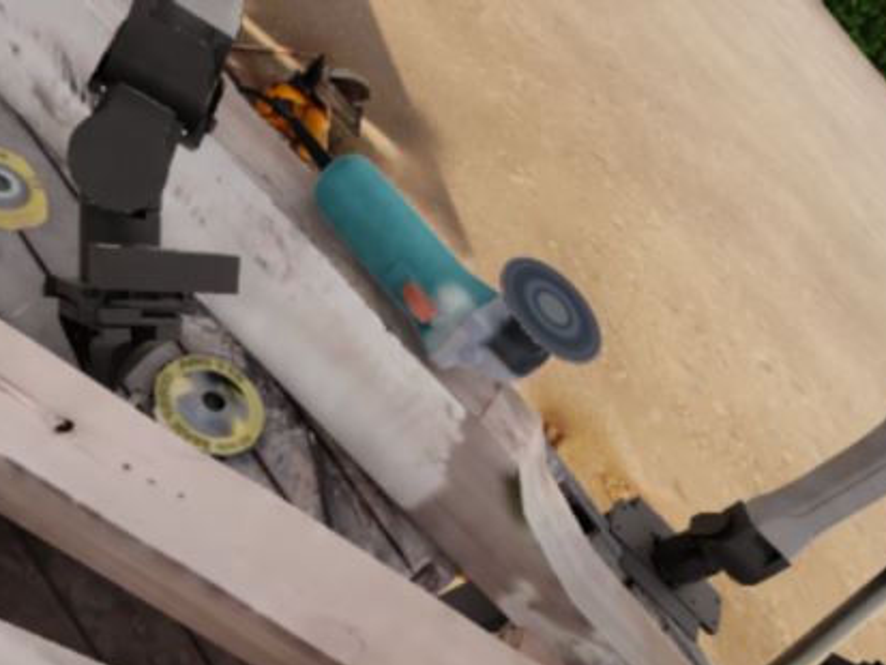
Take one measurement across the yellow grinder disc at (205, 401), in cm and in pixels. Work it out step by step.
Physical span ≈ 10.9 cm
Opposite edges: (157, 371), (261, 436)
Span in pixels = √((261 − 157)² + (436 − 371)²) = 123 px
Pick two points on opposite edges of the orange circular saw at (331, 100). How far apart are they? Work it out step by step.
Physical span ≈ 25.7 cm
Opposite edges: (295, 68), (360, 126)
Span in pixels = √((360 − 295)² + (126 − 68)²) = 87 px
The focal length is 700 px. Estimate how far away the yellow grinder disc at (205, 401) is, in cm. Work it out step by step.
Distance from the camera = focal length × physical span / span in pixels = 700 × 10.9 / 123 = 62.0 cm
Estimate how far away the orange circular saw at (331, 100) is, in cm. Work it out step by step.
Distance from the camera = focal length × physical span / span in pixels = 700 × 25.7 / 87 = 206.8 cm
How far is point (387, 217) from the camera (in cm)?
57.2
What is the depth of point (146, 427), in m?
0.452
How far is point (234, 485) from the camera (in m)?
0.457
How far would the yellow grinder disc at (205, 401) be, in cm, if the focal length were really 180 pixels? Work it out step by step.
Distance from the camera = focal length × physical span / span in pixels = 180 × 10.9 / 123 = 16.0 cm
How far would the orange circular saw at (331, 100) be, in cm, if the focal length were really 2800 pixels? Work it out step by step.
Distance from the camera = focal length × physical span / span in pixels = 2800 × 25.7 / 87 = 827.1 cm
